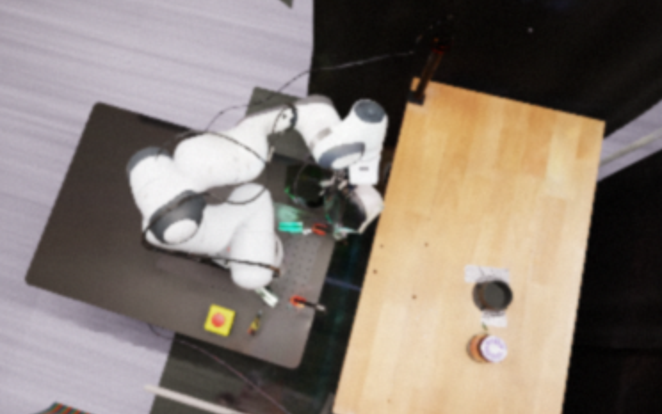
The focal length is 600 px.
Looking at this photo, what's the depth of pixel <404, 295> (m)? Leave out the unit. Answer: 1.83
which is deeper the black cylindrical holder near <488, 285> or pixel <637, 260> Answer: pixel <637, 260>
How far is pixel <637, 260> from the black cylindrical holder near <488, 285> (m)? Leave out the unit. Answer: 0.62
Does pixel <509, 358> lie farther from the camera than pixel <602, 169>? Reply YES or NO. Answer: NO
Pixel <509, 358> is how far from pixel <404, 295> (m)? Leave out the unit. Answer: 0.33
